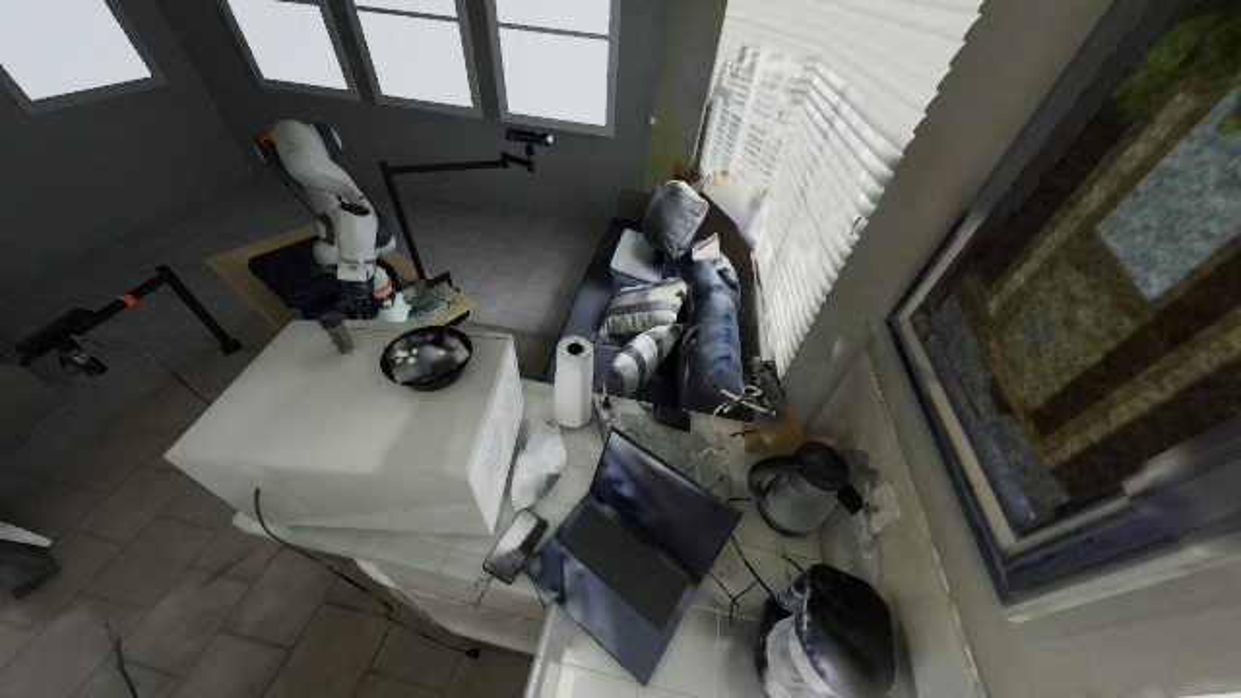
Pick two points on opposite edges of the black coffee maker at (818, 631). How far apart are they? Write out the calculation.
True size ≈ 26.0 cm
Opposite edges: (756, 631), (893, 631)
Apparent size = 893 − 756 = 137 px
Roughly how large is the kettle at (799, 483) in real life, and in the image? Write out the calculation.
True size ≈ 17.2 cm
Opposite edges: (766, 459), (832, 507)
Apparent size = √((832 − 766)² + (507 − 459)²) = 82 px
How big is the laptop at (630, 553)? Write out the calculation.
True size ≈ 37.2 cm
Opposite edges: (583, 628), (682, 472)
Apparent size = √((682 − 583)² + (628 − 472)²) = 185 px
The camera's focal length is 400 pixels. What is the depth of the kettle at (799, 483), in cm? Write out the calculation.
Distance = focal length × true size / apparent size = 400 × 17.2 / 82 = 83.9 cm
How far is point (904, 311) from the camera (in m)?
0.774
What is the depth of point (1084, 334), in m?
0.455
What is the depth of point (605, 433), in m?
1.144
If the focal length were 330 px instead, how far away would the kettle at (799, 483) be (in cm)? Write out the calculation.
Distance = focal length × true size / apparent size = 330 × 17.2 / 82 = 69.2 cm
